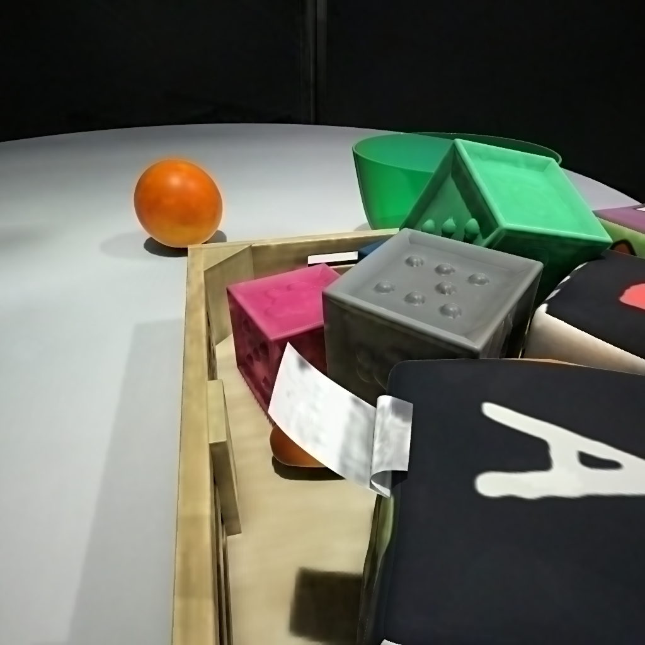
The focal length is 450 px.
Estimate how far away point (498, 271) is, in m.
0.157
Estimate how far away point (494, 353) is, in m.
0.147
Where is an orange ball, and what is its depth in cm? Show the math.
Pixel: (188, 206)
Edges: (148, 233), (207, 174)
Span in pixels = sqrt((207 - 148)**2 + (233 - 174)**2) = 83 px
True span ~ 6.9 cm
Distance from the camera = focal length * true span / span in pixels = 450 * 6.9 / 83 = 37.4 cm
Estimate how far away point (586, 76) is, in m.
1.226
